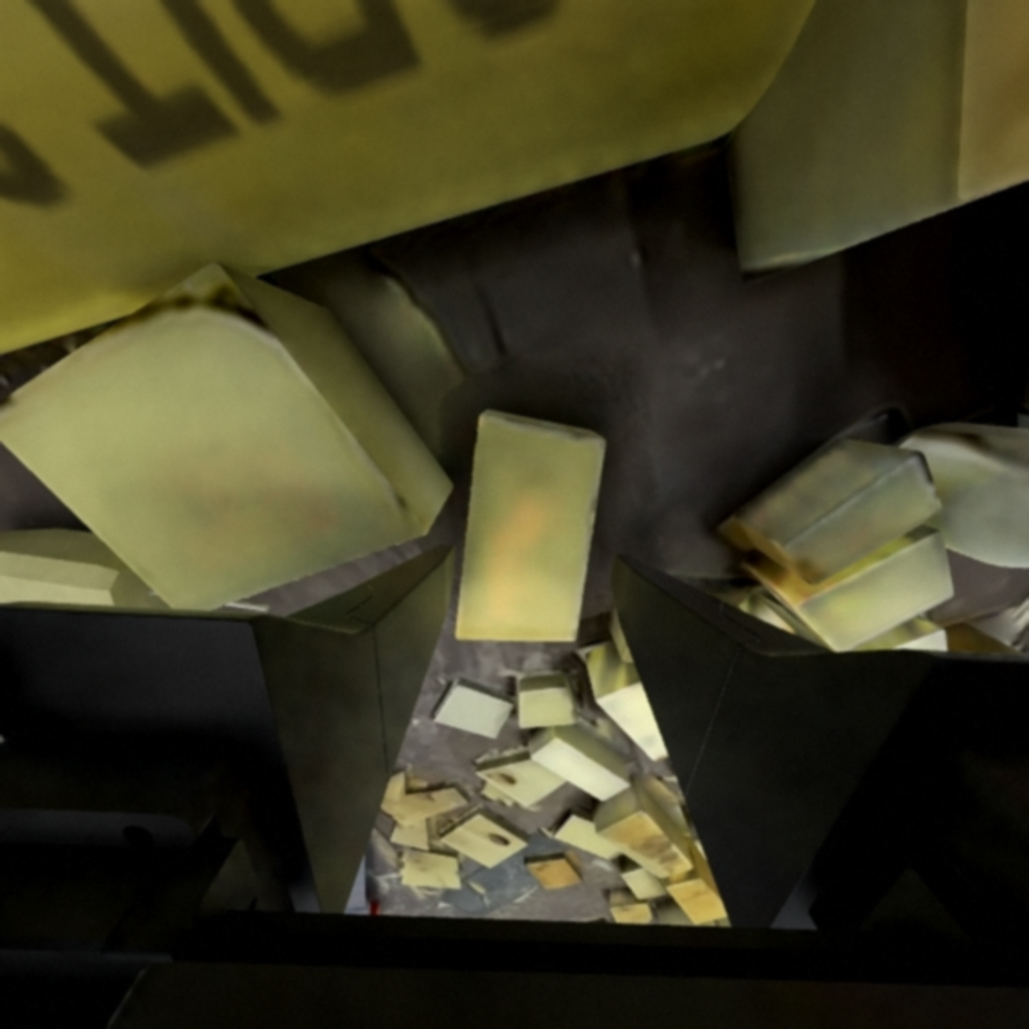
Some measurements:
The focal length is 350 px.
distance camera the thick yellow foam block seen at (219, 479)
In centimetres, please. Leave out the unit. 7.1
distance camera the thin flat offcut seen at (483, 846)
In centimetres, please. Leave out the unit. 17.0
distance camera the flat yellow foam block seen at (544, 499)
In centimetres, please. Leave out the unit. 9.4
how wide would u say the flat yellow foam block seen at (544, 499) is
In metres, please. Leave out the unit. 0.035
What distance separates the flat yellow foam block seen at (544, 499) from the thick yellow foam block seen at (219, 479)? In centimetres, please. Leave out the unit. 7.1
